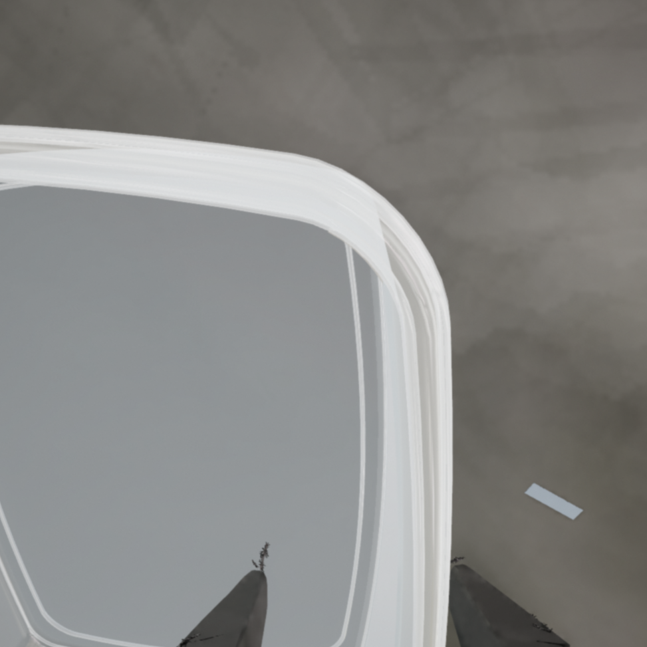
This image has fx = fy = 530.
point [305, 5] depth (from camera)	4.6 in
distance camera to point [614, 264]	5.2 in
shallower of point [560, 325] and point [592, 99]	point [592, 99]
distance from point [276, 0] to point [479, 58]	1.9 in
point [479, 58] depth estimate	4.6 in
